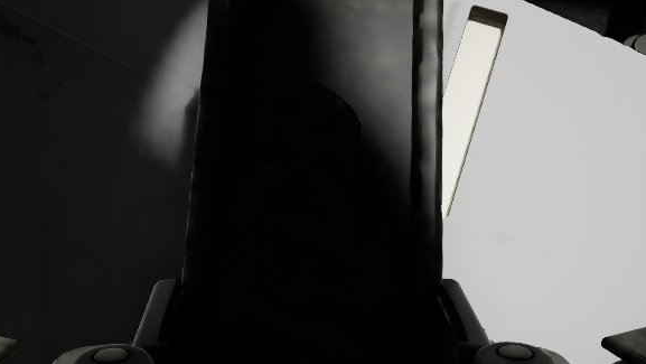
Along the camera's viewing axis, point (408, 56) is 18.8 centimeters out.
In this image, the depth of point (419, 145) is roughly 17.9 centimeters.
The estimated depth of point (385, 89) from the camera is 18.5 centimeters.
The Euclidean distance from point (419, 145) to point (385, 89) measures 1.5 centimeters.
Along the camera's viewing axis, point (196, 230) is 17.2 centimeters out.
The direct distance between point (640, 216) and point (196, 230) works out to 11.3 centimeters.
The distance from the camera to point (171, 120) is 23.2 centimeters.
